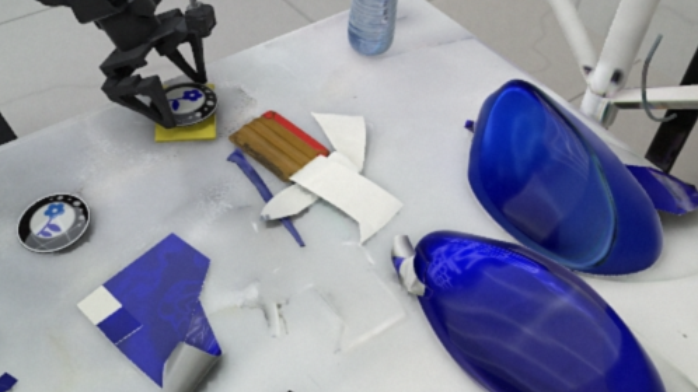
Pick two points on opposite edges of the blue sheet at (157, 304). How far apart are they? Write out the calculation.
Physical size: about 12.4 cm
Opposite edges: (117, 348), (204, 255)
Size in the image = sqrt((204 - 117)^2 + (348 - 255)^2) = 127 px
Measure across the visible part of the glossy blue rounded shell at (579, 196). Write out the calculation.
Physical size: about 26.2 cm
Opposite edges: (465, 125), (662, 249)
Size in the image = sqrt((662 - 465)^2 + (249 - 125)^2) = 233 px
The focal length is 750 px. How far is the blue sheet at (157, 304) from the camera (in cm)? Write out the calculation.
Distance = focal length * physical size / size in the image = 750 * 12.4 / 127 = 73.2 cm
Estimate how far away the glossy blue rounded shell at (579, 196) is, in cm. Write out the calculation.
Distance = focal length * physical size / size in the image = 750 * 26.2 / 233 = 84.3 cm
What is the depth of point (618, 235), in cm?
76.0
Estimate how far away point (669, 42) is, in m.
2.188
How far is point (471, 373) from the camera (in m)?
0.680
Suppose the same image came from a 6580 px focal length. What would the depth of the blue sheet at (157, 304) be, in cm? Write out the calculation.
Distance = focal length * physical size / size in the image = 6580 * 12.4 / 127 = 642.5 cm
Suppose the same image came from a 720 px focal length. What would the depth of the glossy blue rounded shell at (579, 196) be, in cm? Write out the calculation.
Distance = focal length * physical size / size in the image = 720 * 26.2 / 233 = 81.0 cm
